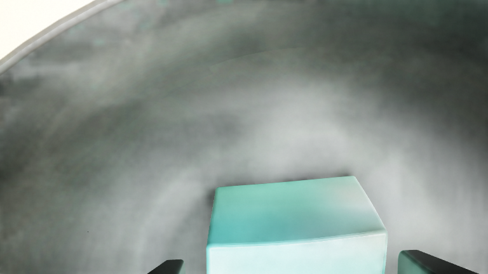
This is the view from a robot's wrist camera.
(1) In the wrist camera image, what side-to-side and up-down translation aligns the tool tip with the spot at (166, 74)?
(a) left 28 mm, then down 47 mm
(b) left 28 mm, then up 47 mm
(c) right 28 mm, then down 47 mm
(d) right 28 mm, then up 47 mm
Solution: (b)
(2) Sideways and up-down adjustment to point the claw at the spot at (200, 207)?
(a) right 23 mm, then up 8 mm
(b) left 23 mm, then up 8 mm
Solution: (b)
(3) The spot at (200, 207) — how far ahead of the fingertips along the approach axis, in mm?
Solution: 25 mm
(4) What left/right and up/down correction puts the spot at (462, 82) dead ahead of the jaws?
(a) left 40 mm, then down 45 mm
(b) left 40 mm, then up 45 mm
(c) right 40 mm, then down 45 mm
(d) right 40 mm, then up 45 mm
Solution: (d)
